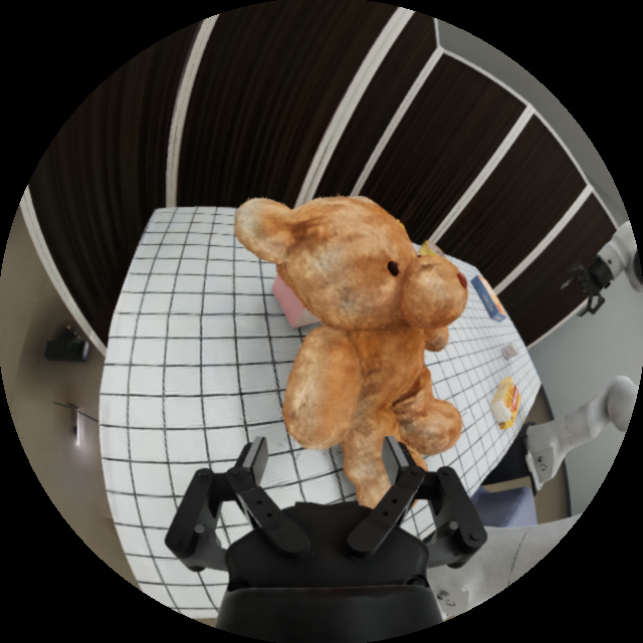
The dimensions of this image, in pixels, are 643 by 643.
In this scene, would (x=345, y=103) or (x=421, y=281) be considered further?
(x=345, y=103)

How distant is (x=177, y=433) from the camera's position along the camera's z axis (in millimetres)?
187

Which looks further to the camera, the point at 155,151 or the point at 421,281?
the point at 155,151

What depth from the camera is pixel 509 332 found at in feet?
2.401

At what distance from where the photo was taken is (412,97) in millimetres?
690

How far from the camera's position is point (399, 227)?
192 mm

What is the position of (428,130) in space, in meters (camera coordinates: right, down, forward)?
(0.573, -1.025, 0.787)

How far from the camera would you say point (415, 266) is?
15.7 centimetres

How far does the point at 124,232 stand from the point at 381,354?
33.16 inches

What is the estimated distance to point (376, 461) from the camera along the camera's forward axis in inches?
7.86

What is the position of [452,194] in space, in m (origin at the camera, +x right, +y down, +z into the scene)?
(0.726, -0.704, 0.950)

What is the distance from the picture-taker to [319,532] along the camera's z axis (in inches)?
2.54

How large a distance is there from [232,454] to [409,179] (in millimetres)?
1393

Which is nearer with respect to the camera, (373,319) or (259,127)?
(373,319)

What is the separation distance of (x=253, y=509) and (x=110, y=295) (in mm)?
931

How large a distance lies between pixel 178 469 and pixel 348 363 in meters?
0.211

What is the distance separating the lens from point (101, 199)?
1.129 feet
